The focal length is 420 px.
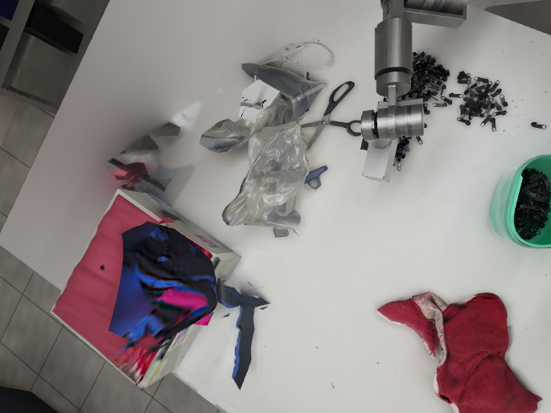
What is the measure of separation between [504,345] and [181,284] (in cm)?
74.1

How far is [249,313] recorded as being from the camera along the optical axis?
43.72 inches

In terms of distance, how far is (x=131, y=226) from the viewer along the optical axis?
1015mm

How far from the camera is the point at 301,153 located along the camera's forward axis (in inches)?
38.04

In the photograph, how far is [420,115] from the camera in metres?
0.66

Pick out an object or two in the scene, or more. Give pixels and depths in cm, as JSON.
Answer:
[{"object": "black handled scissors", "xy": [326, 120], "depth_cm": 108.6}, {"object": "red cloth rag", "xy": [474, 325], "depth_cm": 93.8}, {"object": "teal green container", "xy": [548, 164], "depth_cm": 87.5}]

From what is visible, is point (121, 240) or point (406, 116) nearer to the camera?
point (406, 116)

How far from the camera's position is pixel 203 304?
0.92 metres

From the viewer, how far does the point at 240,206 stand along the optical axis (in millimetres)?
957

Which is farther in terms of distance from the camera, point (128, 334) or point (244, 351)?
point (244, 351)

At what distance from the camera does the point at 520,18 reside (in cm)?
152.5

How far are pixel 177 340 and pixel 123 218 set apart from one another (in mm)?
333

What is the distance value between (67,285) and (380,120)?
0.86 metres

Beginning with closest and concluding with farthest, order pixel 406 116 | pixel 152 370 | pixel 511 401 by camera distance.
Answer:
pixel 406 116
pixel 511 401
pixel 152 370

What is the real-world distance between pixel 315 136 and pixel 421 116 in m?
0.45

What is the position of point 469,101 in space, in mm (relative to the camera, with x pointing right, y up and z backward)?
(456, 247, -997)

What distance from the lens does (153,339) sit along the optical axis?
985 millimetres

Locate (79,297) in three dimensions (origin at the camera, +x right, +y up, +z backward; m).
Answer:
(-0.500, -0.232, -1.045)
